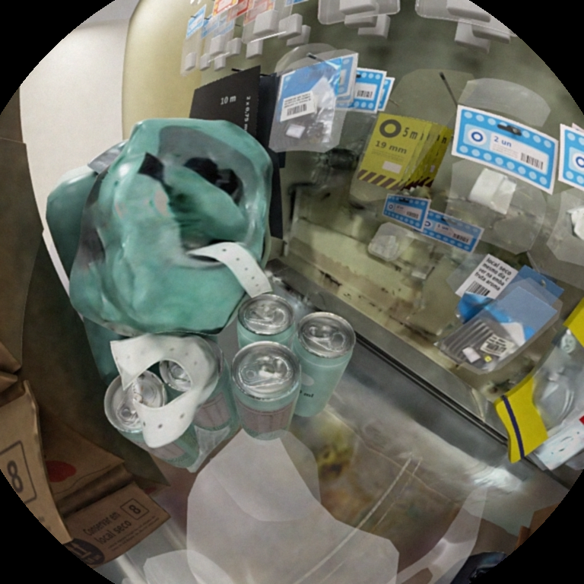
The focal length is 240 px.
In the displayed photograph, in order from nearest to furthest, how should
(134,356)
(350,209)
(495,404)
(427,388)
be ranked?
1. (134,356)
2. (495,404)
3. (427,388)
4. (350,209)

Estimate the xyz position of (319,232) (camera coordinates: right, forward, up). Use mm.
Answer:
(60, 496, 129)

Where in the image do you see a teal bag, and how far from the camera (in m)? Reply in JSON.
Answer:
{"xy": [133, 230], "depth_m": 0.114}

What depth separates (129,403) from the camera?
13.1 centimetres

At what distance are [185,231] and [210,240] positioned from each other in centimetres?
2.9

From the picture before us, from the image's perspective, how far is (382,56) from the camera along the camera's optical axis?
22.4cm

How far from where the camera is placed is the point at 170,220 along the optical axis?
0.14m

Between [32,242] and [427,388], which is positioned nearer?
[32,242]

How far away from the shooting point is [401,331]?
437mm

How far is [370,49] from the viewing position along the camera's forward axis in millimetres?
227

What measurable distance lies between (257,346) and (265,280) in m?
0.06

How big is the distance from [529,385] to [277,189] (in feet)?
1.25

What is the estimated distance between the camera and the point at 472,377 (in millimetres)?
341

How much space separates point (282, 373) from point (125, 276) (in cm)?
13.0

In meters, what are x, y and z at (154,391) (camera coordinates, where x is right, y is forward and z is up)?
(-0.103, 0.145, -0.075)

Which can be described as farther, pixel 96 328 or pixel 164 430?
pixel 96 328

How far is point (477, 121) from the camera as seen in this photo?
0.12 metres

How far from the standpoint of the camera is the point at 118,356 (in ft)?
0.42
